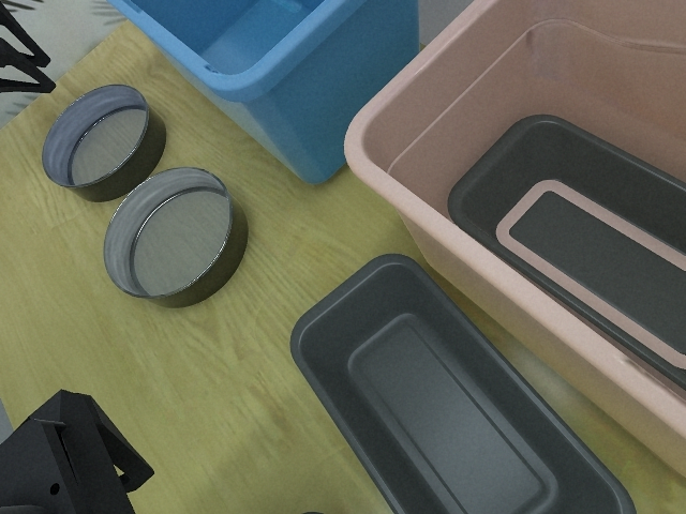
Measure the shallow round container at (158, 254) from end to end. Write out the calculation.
Physical span ≈ 15.2 cm
Opposite edges: (123, 292), (227, 189)
Span in pixels = √((227 − 123)² + (292 − 189)²) = 146 px
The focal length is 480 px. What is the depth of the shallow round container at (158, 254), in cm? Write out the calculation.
Depth = focal length × physical span ÷ span in pixels = 480 × 15.2 ÷ 146 = 50.0 cm
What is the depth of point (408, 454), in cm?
38.3
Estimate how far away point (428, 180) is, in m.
0.386
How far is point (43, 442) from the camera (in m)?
0.180
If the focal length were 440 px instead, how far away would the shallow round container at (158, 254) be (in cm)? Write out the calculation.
Depth = focal length × physical span ÷ span in pixels = 440 × 15.2 ÷ 146 = 45.8 cm
